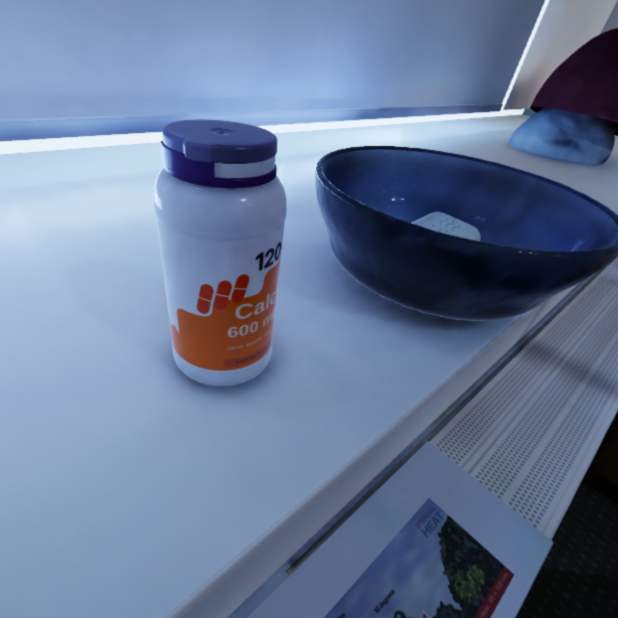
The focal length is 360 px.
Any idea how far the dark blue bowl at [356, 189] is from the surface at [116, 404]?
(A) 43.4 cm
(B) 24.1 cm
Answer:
B
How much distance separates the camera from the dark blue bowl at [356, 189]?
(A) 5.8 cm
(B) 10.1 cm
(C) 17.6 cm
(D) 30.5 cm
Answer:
D
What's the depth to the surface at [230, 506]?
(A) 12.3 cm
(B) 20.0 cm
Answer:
A
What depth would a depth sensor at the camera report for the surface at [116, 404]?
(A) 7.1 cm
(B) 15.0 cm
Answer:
B
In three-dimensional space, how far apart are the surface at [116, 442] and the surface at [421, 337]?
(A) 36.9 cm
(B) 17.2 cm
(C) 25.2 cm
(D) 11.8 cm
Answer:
B
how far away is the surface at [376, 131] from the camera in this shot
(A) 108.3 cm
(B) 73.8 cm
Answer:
B
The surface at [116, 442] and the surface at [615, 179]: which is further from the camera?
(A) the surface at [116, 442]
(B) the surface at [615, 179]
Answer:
B
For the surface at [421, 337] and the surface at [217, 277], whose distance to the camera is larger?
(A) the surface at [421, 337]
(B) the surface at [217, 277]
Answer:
A
